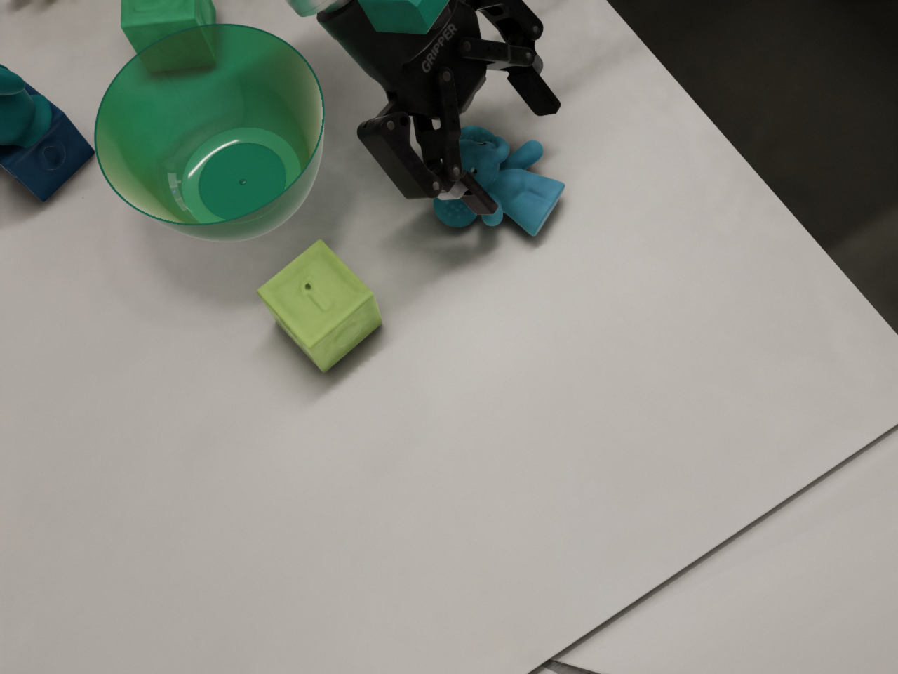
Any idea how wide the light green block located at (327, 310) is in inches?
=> 2.9 inches
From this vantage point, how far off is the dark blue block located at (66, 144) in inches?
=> 24.6 inches
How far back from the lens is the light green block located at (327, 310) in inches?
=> 21.6 inches
